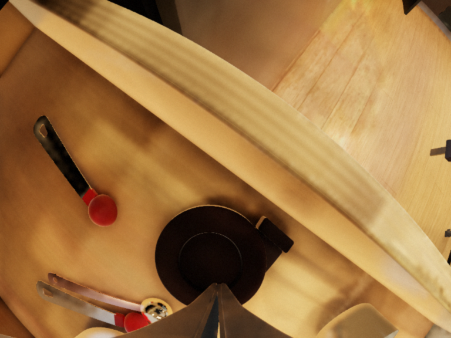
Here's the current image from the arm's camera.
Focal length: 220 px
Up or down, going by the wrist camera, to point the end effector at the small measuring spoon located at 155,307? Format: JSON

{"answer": "down"}

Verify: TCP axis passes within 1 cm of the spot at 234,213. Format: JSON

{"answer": false}

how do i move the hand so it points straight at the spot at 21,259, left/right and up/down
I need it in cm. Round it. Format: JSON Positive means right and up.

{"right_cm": -17, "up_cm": -3}

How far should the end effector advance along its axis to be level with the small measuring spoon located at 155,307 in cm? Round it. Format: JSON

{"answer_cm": 1}

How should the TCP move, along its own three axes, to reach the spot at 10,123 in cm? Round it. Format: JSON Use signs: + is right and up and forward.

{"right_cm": -18, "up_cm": 7, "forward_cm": 7}

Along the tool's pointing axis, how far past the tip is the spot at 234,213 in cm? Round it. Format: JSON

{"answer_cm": 3}

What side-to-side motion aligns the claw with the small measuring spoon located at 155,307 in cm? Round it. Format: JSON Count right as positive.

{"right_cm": -4}

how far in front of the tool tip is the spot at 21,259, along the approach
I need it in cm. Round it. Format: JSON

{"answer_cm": 2}

